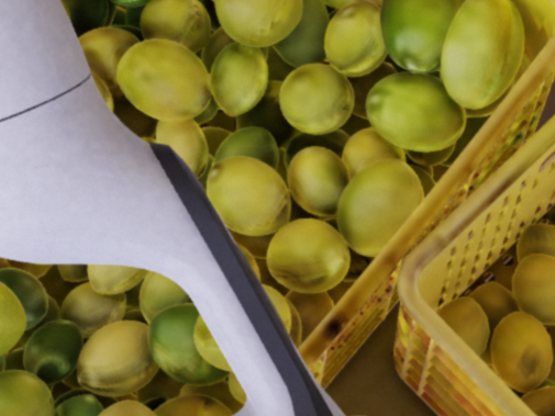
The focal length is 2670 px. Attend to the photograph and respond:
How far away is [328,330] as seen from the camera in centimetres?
170.7

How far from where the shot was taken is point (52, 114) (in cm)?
140.0

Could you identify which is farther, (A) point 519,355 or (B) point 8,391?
(A) point 519,355

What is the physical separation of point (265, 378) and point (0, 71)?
0.740ft

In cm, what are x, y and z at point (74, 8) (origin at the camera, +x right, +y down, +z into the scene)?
(-14.5, -14.2, 189.9)

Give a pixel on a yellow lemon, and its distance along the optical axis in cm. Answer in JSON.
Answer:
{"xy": [176, 88], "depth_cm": 183.3}

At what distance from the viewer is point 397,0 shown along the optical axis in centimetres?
184.2

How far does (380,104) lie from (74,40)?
0.446 m

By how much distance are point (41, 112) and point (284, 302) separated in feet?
1.320

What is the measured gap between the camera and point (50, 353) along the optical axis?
1803 millimetres

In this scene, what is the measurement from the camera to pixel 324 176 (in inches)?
72.47

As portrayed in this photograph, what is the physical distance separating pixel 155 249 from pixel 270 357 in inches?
3.52

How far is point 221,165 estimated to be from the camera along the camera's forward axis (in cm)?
183.0

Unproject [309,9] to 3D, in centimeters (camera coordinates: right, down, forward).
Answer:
(2.3, -14.1, 188.9)

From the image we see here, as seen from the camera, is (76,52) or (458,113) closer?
(76,52)

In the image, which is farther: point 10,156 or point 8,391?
point 8,391

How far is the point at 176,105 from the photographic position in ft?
6.027

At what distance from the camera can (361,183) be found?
5.968 feet
